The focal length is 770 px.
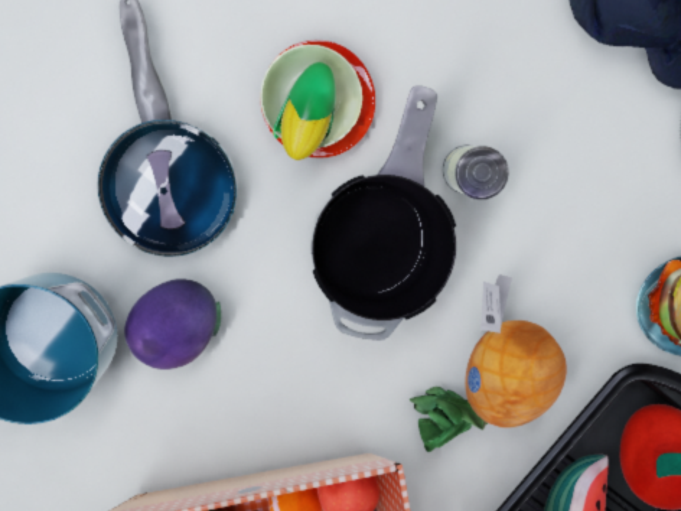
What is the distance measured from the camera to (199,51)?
658 millimetres

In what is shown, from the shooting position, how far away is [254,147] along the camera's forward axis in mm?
672

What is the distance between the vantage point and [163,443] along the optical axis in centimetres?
70.8

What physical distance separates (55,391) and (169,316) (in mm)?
146

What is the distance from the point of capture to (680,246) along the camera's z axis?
0.699 m

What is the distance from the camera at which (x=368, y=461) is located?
26.14 inches

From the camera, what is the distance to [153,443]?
707mm

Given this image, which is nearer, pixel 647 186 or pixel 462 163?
pixel 462 163

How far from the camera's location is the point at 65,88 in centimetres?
65.8

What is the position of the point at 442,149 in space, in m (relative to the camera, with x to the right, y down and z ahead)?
(0.089, -0.093, 0.678)

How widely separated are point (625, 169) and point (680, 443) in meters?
0.243

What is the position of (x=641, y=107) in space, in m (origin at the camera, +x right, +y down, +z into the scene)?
(0.266, -0.131, 0.679)

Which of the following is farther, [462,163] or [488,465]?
[488,465]

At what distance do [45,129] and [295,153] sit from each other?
222mm

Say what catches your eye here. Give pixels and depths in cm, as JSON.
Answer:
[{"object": "teal pot", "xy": [6, 368], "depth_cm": 68.1}, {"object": "orange fruit", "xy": [507, 367], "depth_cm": 62.3}, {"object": "black pot", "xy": [370, 277], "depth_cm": 68.1}, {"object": "purple plush toy", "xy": [152, 335], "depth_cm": 62.6}]

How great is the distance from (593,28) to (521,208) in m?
0.162

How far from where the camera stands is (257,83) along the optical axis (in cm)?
66.4
